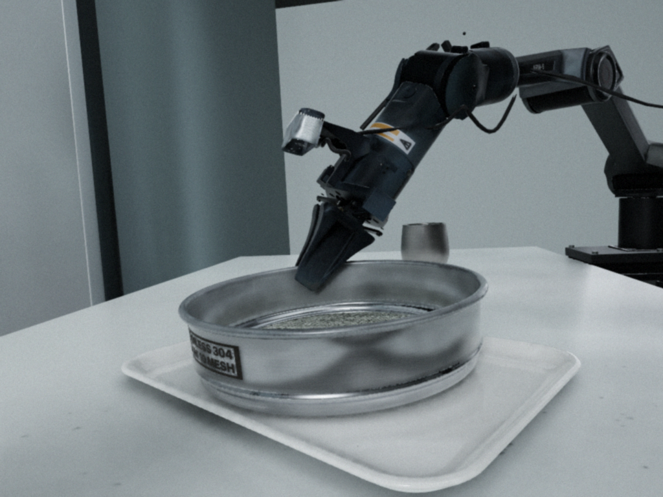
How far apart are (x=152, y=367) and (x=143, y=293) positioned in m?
0.381

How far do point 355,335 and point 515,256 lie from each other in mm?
749

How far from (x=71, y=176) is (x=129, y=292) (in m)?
0.413

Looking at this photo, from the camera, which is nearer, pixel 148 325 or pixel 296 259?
pixel 148 325

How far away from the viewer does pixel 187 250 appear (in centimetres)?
191.3

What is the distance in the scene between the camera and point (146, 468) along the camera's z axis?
0.698 ft

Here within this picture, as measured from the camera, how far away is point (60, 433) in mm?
251

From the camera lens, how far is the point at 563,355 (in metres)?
0.299

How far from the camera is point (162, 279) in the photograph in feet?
5.577

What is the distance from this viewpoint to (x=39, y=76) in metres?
1.134

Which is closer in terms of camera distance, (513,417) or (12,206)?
(513,417)

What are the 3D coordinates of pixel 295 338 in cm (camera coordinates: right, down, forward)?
(-1.8, 4.4, 23.2)

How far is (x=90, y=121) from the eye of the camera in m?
1.325

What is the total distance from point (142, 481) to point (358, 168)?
293 millimetres

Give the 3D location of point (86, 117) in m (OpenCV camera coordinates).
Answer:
(-0.677, -0.362, 1.306)

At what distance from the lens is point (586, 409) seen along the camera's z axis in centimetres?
24.8

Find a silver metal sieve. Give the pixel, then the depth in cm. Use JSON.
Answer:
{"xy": [229, 309], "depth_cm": 38.4}

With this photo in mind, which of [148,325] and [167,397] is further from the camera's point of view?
[148,325]
